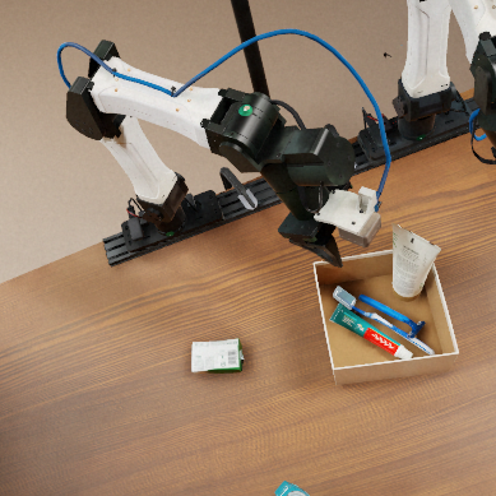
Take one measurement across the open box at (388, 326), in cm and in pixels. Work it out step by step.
Actual span ≈ 20.3 cm
Opposite edges: (376, 252), (397, 377)
Span in the image = √((397 - 376)² + (377 - 252)²) = 127 px
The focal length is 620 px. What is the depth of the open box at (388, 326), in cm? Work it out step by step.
Depth = focal length × actual span / span in the image = 620 × 20.3 / 127 = 99.1 cm
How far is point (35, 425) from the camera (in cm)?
115.0
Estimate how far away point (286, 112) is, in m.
2.21
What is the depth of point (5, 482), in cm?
111.7
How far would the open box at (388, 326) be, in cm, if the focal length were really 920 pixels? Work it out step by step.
Depth = focal length × actual span / span in the image = 920 × 20.3 / 127 = 147.1 cm
